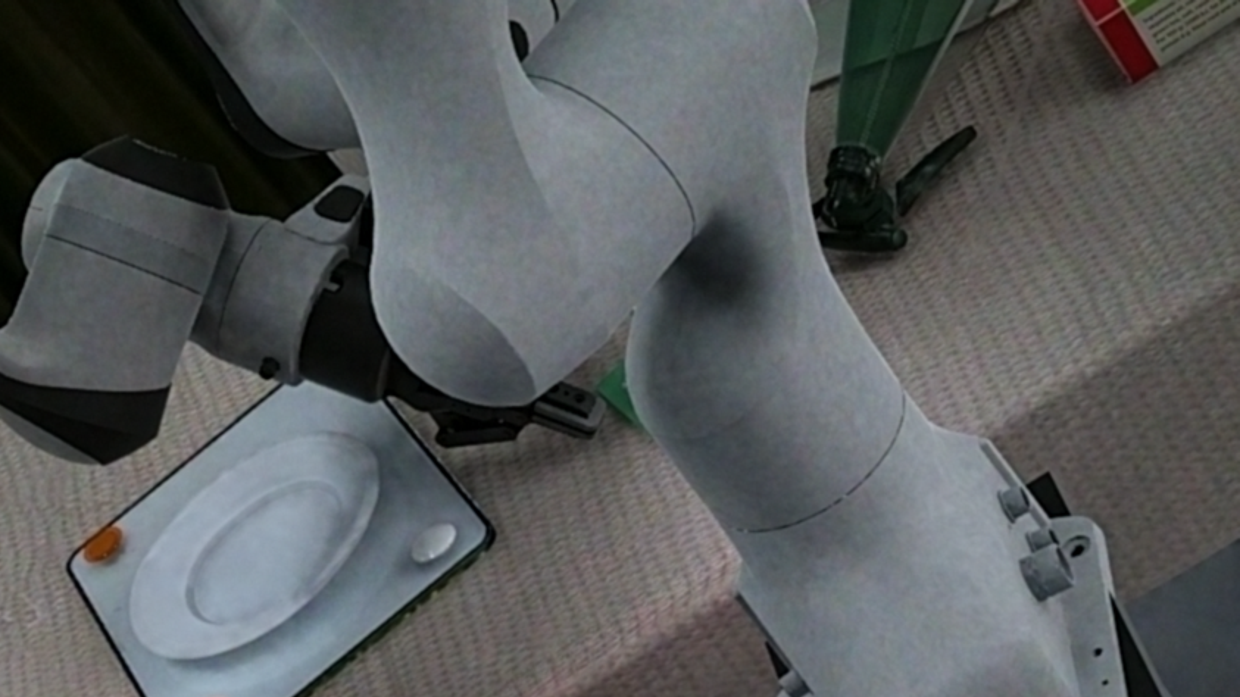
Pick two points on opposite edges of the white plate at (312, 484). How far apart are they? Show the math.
Actual size ≈ 18.1 cm
Edges: (142, 643), (367, 444)
Size in the image = √((367 − 142)² + (643 − 444)²) = 300 px
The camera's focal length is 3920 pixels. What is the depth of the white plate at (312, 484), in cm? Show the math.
Depth = focal length × actual size / size in the image = 3920 × 18.1 / 300 = 236.5 cm
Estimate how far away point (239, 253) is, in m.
2.25
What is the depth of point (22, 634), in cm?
248.8
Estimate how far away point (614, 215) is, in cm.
172.3
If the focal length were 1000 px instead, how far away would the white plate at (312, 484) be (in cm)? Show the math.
Depth = focal length × actual size / size in the image = 1000 × 18.1 / 300 = 60.3 cm
